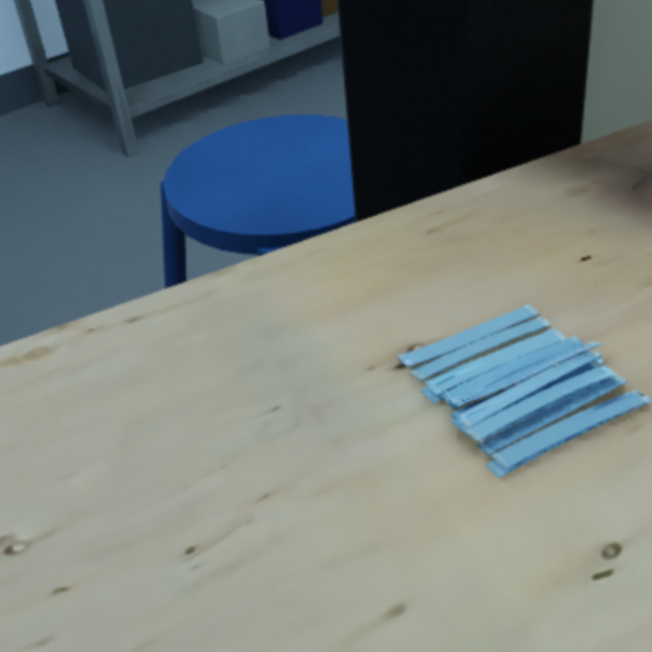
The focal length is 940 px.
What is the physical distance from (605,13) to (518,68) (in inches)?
35.61

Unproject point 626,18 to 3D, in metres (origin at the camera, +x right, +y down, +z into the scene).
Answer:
(0.482, -0.493, 1.463)

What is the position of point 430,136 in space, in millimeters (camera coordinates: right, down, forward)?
(85, -154, 755)

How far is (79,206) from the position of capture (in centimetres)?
212.3

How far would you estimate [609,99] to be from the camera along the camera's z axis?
154.4 centimetres

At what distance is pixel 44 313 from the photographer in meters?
1.822

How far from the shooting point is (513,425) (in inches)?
17.80

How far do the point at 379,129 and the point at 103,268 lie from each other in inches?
48.15

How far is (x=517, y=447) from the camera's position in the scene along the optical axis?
17.48 inches

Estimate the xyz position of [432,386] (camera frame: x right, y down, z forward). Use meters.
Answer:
(0.055, 0.031, 0.481)

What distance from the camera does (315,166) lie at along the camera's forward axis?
4.158 feet

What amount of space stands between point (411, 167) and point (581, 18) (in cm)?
18.3

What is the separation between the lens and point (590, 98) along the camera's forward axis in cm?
158.5

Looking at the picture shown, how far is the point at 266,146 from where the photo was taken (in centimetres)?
132.0

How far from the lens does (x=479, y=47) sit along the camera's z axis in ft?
2.217
